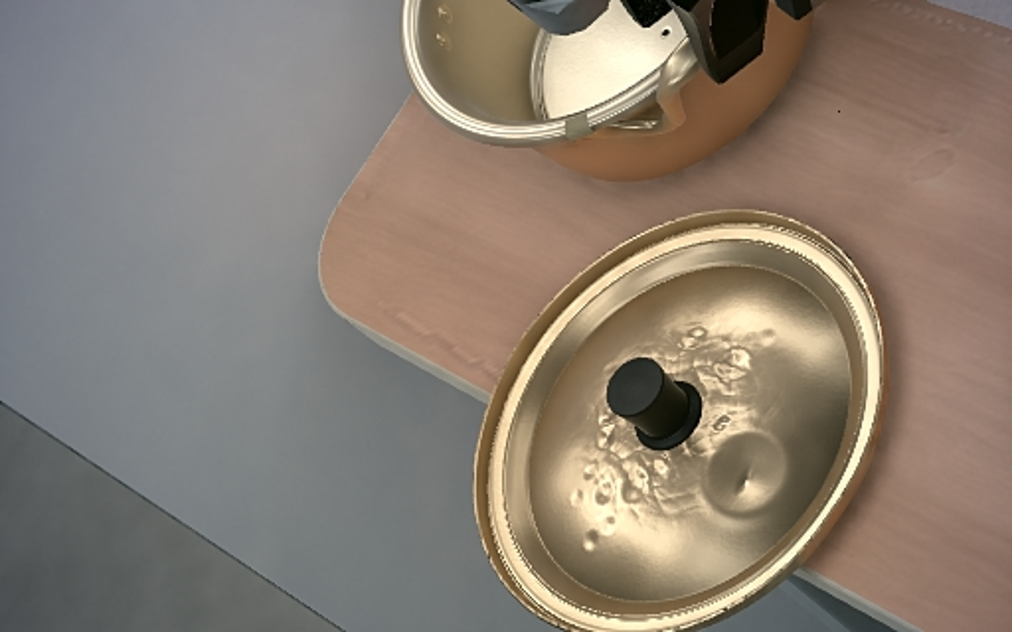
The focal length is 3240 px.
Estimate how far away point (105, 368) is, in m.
1.264
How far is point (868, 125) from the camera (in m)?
1.173
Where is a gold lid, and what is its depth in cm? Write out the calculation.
Location: (593, 463)
Opposite edges: (512, 596), (849, 258)
Apparent size = sqrt((849 - 512)^2 + (596 - 258)^2) = 477 px
Real size: about 17.0 cm
Depth = focal length * real size / apparent size = 3240 * 17.0 / 477 = 115.5 cm
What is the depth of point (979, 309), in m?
1.106
